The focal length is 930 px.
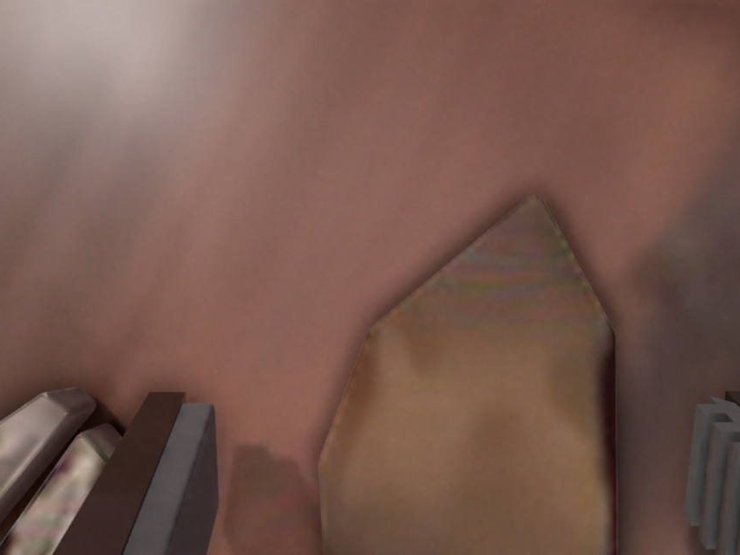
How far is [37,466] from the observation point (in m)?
0.101

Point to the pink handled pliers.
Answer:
(8,453)

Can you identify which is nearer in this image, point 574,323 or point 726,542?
point 726,542

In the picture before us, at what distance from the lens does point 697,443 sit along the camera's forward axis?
0.090 m

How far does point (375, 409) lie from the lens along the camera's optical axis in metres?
0.107

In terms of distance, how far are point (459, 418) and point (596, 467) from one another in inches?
0.65

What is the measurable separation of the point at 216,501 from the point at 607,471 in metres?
0.045

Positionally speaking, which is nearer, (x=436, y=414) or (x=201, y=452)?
(x=201, y=452)

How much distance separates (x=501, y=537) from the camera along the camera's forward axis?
106 mm

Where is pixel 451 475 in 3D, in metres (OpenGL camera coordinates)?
(0.009, -0.023, -0.106)

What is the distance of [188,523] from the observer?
0.075 metres

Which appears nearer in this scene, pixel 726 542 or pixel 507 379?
pixel 726 542

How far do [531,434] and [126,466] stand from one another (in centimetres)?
4.9

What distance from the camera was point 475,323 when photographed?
0.353 feet

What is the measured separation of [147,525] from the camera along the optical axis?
0.225 ft

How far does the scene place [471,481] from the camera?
0.106 meters

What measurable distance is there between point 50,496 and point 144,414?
20 millimetres

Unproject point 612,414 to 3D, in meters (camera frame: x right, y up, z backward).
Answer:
(0.028, -0.016, -0.107)
